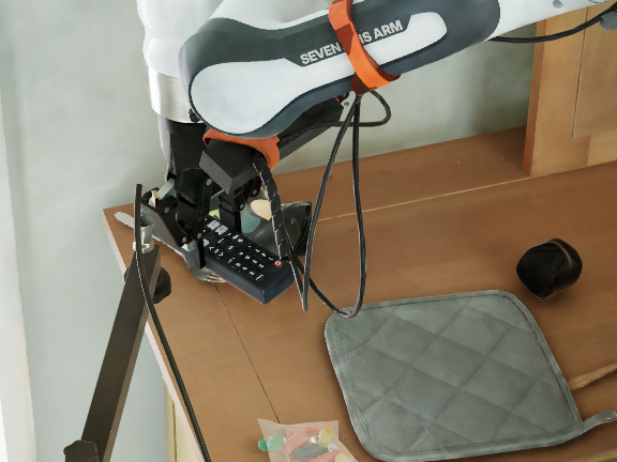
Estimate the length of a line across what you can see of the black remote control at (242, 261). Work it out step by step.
Real span ≈ 4.6 cm
Edges: (229, 283), (254, 241)
Span in the image = √((254 − 229)² + (283 − 241)²) = 49 px
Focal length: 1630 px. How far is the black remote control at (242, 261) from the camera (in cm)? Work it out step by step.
Distance from the camera = focal length × real span ÷ span in the image = 1630 × 4.6 ÷ 49 = 153.0 cm
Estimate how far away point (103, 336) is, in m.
1.930
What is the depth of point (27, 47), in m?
1.637
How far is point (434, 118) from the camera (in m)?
1.853
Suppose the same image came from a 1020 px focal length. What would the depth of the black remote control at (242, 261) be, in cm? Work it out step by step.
Distance from the camera = focal length × real span ÷ span in the image = 1020 × 4.6 ÷ 49 = 95.8 cm
